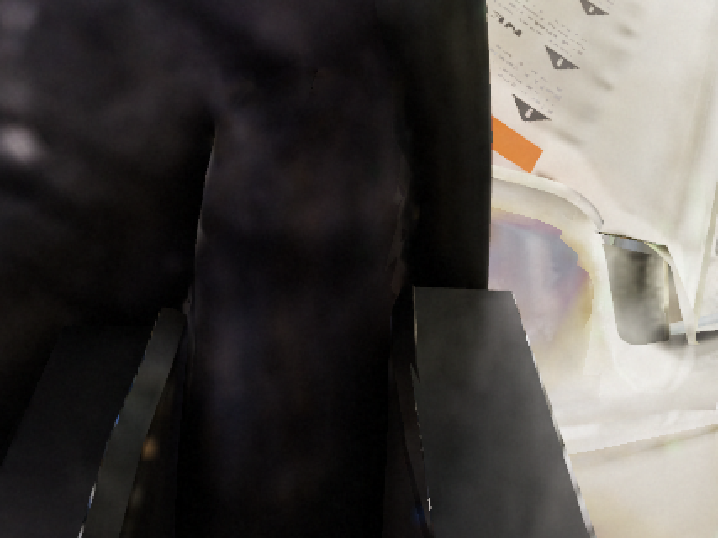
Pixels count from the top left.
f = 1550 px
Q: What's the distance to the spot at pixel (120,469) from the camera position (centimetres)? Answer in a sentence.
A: The spot at pixel (120,469) has a depth from the camera of 6.2 cm.
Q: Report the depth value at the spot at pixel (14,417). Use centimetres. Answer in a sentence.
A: Along the camera's viewing axis, the spot at pixel (14,417) is 7.9 cm out.
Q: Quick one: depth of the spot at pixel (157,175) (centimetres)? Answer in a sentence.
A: The distance between the lens and the spot at pixel (157,175) is 7.5 cm.
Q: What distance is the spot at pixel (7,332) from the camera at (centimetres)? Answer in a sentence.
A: The z-distance from the camera to the spot at pixel (7,332) is 7.7 cm.
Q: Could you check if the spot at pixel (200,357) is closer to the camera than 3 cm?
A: nope
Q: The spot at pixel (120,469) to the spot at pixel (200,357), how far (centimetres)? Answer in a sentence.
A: The 3D distance between the spot at pixel (120,469) and the spot at pixel (200,357) comes to 1.0 cm.
